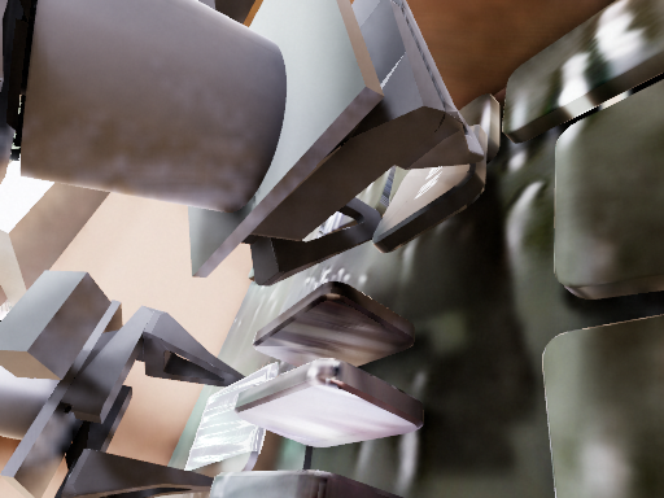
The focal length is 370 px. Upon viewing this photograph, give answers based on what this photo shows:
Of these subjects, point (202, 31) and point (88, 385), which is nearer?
point (202, 31)

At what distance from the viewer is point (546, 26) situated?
221mm

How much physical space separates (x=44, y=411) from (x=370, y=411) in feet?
0.558

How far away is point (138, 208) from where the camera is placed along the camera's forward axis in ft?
1.540

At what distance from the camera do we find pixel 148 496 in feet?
0.708

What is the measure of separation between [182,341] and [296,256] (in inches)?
5.39

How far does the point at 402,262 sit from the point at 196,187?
172 millimetres

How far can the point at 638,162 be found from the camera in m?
0.135

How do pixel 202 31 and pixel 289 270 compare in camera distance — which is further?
pixel 289 270

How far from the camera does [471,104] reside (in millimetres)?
257

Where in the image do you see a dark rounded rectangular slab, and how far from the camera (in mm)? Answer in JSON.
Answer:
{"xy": [586, 68], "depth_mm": 182}

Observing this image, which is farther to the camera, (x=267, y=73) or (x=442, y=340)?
(x=442, y=340)

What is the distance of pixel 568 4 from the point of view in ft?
0.685

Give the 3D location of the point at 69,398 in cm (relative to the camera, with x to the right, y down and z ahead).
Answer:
(-14.2, 8.1, 19.8)

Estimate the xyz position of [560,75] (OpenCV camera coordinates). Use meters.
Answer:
(0.122, -0.092, 0.195)

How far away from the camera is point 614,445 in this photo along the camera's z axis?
0.099 m

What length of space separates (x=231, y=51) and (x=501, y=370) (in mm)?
150

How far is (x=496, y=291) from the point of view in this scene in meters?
0.174
